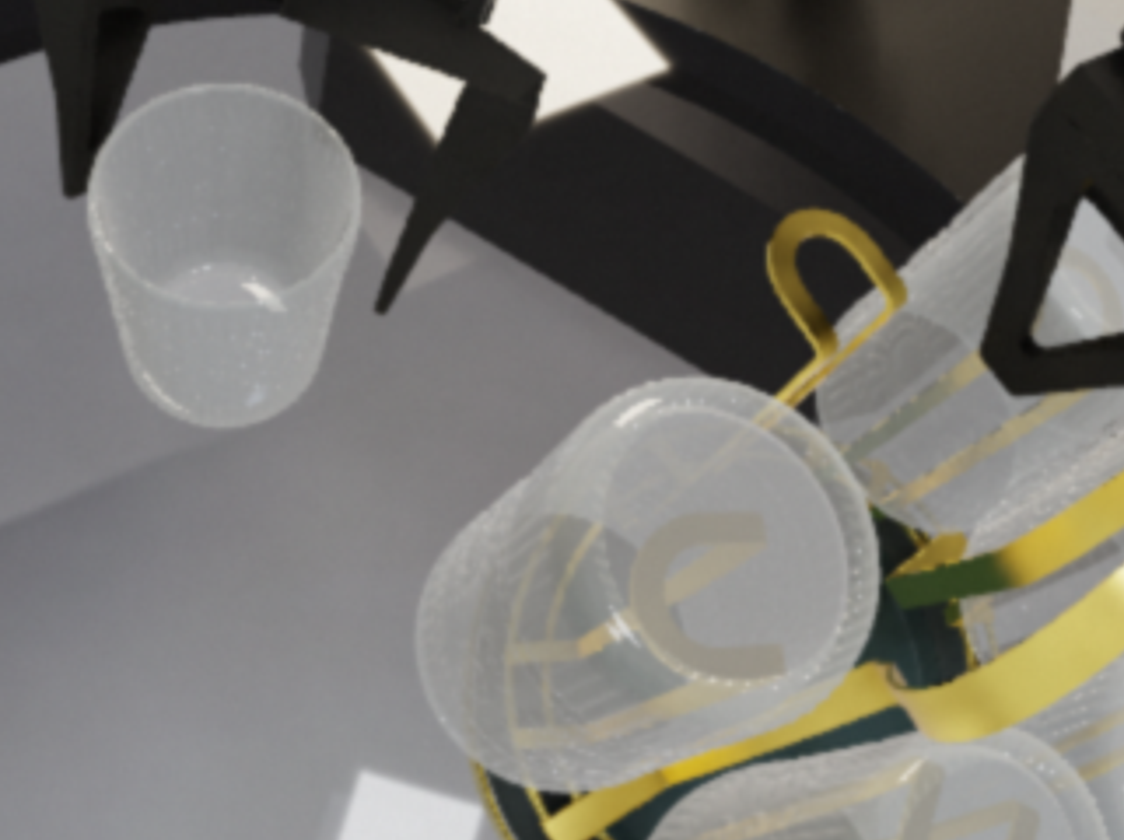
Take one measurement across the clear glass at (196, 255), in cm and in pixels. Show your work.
Actual size ≈ 7.2 cm
Opposite edges: (94, 255), (352, 255)
Size in pixels = 352 − 94 = 258 px
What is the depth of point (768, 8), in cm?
81.8
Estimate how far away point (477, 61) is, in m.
0.268
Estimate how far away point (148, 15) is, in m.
0.322
